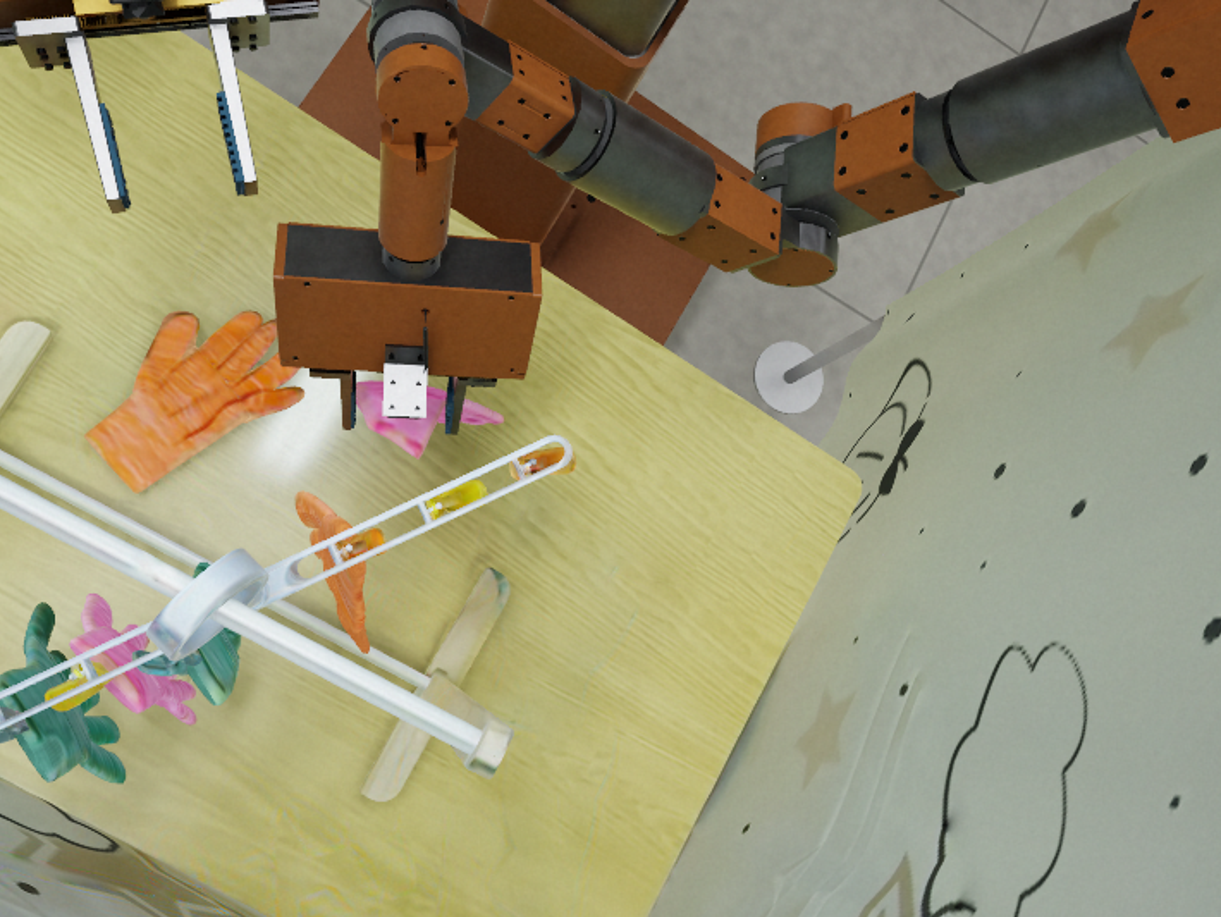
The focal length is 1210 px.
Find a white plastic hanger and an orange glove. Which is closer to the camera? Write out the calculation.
White plastic hanger: pixel (226, 584), depth ≈ 57.3 cm
Orange glove: pixel (195, 410), depth ≈ 100.2 cm
Compare the depths: 57.3 < 100.2
Closer: white plastic hanger
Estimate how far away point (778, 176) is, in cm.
82.0
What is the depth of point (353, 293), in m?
0.717
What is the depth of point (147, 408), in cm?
99.2
